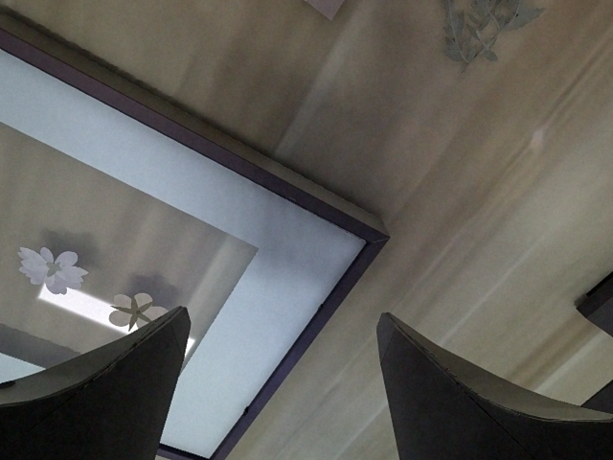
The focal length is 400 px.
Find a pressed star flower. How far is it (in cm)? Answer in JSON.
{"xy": [131, 315], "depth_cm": 24.0}
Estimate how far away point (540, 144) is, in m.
0.224
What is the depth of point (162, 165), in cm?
20.1
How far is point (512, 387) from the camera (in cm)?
8.2
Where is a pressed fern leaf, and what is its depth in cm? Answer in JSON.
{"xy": [449, 9], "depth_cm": 19.1}
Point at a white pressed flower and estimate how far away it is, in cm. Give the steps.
Position in the image: (61, 272)
Opposite edges: (21, 266), (82, 275)
Apparent size = √((82 - 21)² + (275 - 266)²) = 62 px
Actual size ≈ 3.3 cm
Depth = focal length × actual size / apparent size = 400 × 3.3 / 62 = 21.3 cm
